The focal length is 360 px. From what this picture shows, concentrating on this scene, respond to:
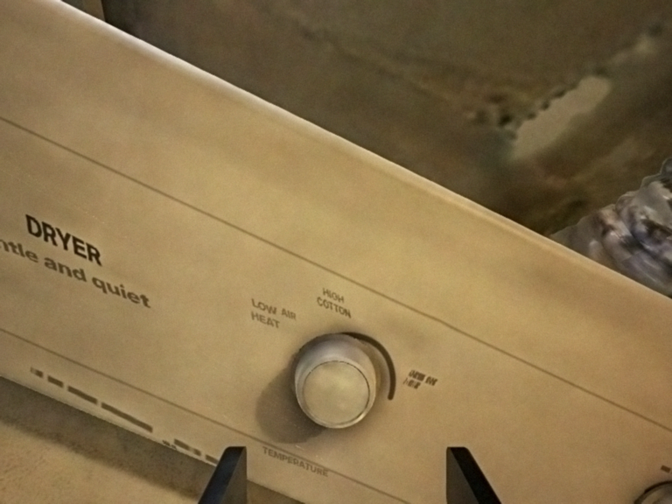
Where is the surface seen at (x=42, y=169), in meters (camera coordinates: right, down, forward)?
(-0.131, -0.037, 0.162)

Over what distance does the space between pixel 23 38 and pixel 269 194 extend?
126 millimetres

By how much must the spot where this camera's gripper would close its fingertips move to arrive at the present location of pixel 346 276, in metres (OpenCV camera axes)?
(0.001, -0.060, 0.045)

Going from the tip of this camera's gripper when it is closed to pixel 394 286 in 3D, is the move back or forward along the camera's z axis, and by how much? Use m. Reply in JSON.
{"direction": "forward", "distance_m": 0.046}

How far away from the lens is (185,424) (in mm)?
172

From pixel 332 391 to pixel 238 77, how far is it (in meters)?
0.47

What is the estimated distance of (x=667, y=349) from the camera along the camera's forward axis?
175 millimetres

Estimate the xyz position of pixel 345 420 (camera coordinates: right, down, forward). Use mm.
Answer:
(4, 71, 154)

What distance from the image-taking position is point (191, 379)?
0.17m

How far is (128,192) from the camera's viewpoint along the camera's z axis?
0.538ft

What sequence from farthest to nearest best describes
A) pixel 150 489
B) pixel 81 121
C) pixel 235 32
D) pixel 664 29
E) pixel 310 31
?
pixel 235 32, pixel 310 31, pixel 664 29, pixel 150 489, pixel 81 121

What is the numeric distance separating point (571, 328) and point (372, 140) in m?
0.38

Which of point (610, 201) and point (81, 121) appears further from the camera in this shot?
point (610, 201)

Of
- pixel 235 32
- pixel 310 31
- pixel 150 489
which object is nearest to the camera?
pixel 150 489

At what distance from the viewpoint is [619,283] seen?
0.566 ft

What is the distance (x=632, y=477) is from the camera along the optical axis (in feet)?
0.59

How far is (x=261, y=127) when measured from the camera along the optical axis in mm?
163

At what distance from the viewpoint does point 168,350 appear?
169 mm

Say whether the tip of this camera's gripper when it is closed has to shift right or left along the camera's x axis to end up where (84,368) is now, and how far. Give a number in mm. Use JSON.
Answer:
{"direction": "left", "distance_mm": 120}

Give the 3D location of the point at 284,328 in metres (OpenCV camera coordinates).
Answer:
(-0.024, 0.036, 0.169)

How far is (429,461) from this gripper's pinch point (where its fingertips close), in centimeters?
7.4

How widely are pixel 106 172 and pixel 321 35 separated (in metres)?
0.34

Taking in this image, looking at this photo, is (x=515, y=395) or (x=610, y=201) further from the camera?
(x=610, y=201)

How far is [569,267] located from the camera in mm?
171

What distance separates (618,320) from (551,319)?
3.2cm

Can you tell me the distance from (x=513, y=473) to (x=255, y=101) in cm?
21.6
